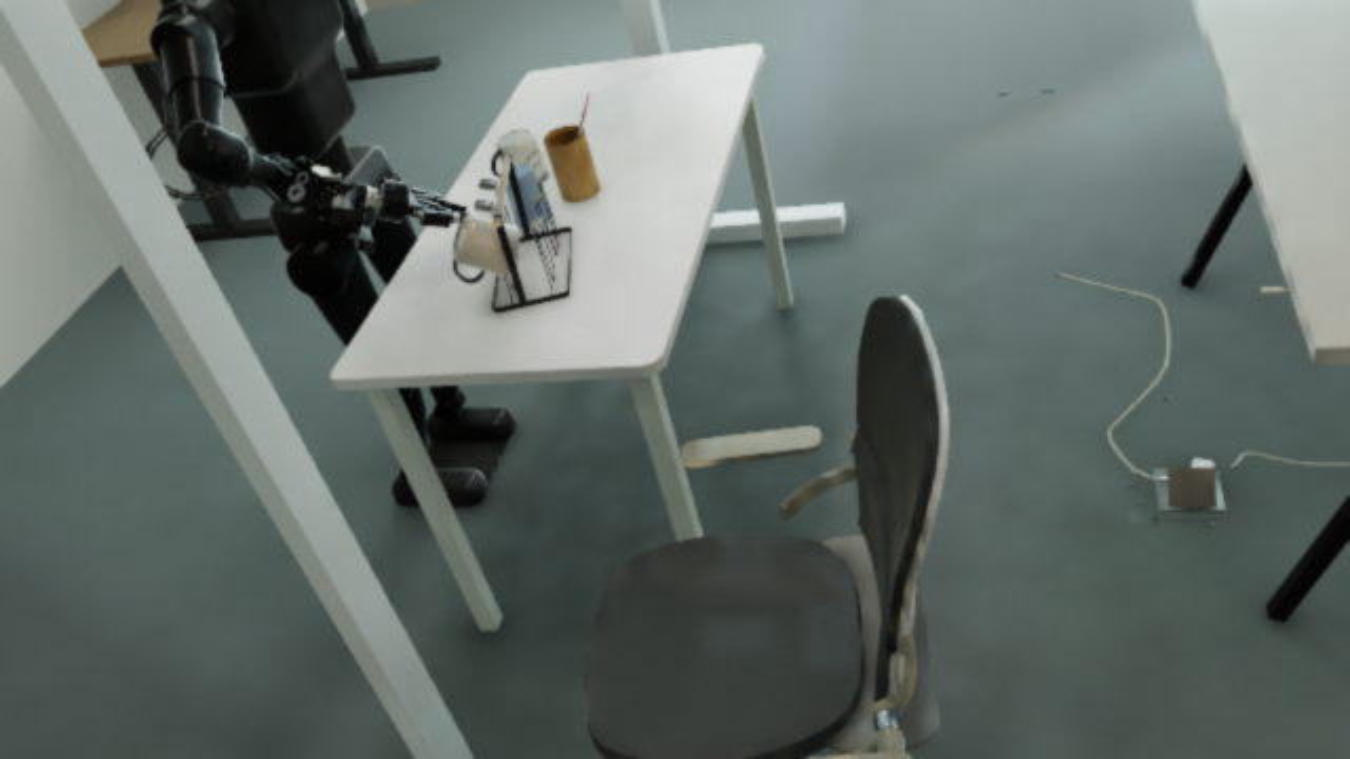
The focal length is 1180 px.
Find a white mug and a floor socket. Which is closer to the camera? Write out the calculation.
White mug: pixel (477, 232), depth: about 199.8 cm
Floor socket: pixel (1190, 492), depth: about 233.5 cm
Compare the depths: 199.8 < 233.5
Answer: white mug
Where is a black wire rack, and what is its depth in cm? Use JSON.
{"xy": [526, 226], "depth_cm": 224.5}
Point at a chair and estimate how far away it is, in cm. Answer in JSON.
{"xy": [808, 671], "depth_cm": 168.6}
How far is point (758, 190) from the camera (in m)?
2.944
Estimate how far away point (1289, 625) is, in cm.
208.5
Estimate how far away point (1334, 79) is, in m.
2.054
